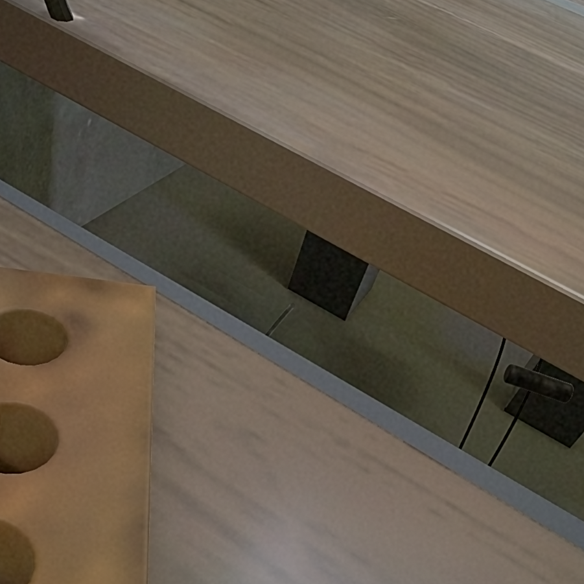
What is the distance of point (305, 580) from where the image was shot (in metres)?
0.181

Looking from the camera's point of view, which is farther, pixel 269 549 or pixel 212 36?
pixel 212 36

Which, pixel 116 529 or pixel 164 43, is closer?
pixel 116 529

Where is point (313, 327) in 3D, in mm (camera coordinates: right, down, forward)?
(43, 71, 1489)

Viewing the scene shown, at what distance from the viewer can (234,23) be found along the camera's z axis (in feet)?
0.937

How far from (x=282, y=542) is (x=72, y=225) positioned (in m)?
0.139

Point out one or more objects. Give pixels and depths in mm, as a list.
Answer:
- tan block (61, 553): 126 mm

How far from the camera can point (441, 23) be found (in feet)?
1.129

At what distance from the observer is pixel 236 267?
1569 millimetres

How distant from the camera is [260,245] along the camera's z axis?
5.400 feet

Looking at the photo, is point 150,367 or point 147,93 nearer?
point 150,367

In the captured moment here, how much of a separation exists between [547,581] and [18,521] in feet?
0.469

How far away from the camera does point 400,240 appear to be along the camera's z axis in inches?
8.84

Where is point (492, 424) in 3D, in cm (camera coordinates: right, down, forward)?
(38.5, 25.5, 140.9)

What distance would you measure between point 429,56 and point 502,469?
3.767 ft

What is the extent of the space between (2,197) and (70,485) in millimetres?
157

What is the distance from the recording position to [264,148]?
0.232 m

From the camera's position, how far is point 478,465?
0.227 metres
